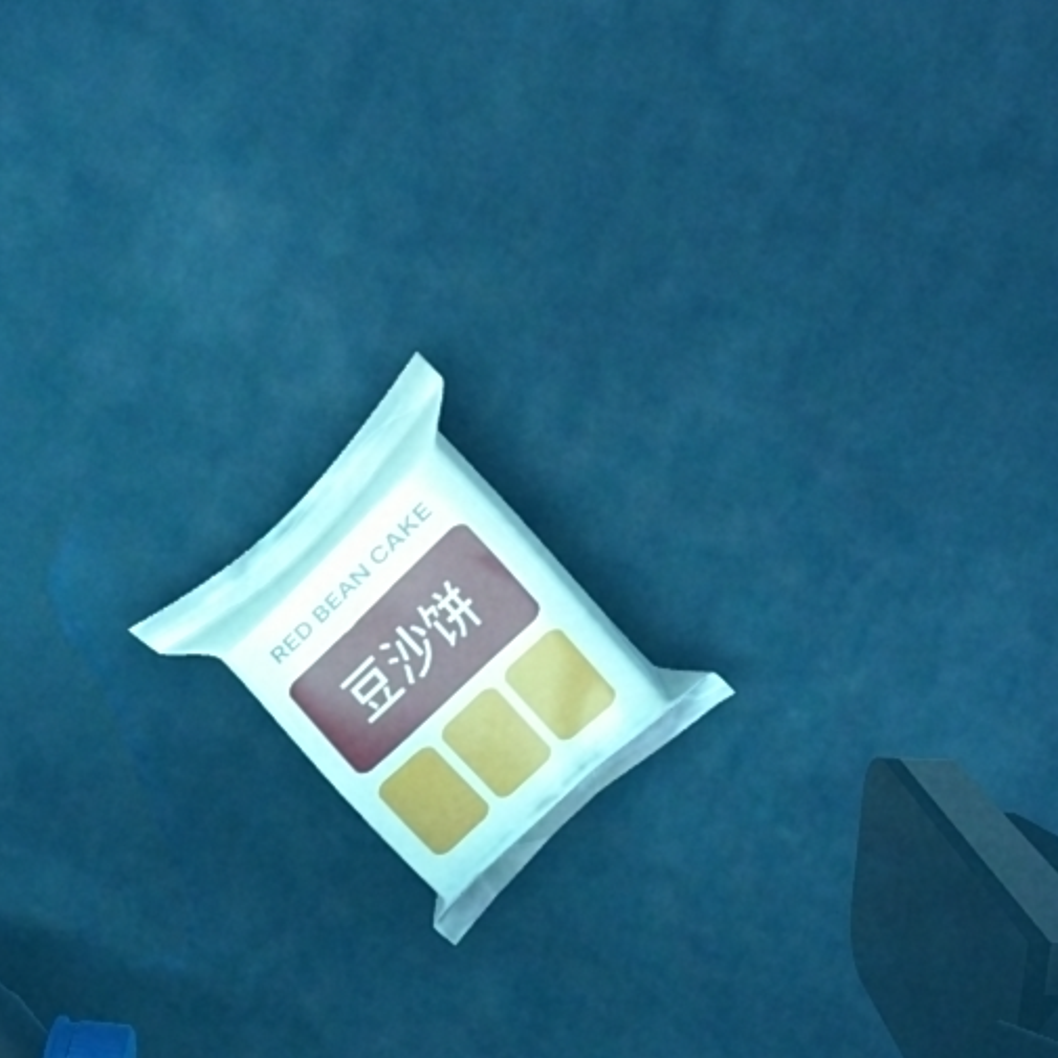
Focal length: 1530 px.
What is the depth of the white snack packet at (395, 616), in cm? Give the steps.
Real size ≈ 10.0 cm
Edge pixels: (293, 511), (580, 806)
Size in pixels = √((580 - 293)² + (806 - 511)²) = 412 px
Distance from the camera = focal length × real size / size in pixels = 1530 × 10.0 / 412 = 37.1 cm
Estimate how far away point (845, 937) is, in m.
0.399
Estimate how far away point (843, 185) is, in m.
0.355
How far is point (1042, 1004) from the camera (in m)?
0.107
